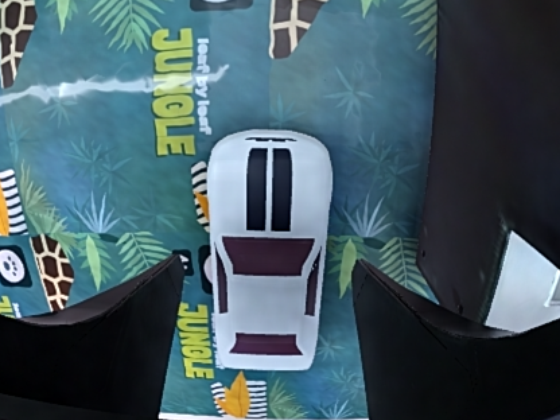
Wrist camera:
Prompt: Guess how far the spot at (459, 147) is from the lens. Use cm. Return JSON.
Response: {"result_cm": 14}

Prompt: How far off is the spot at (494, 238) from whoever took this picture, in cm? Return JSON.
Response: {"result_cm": 12}

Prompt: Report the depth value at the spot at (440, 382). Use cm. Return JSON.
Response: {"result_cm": 7}

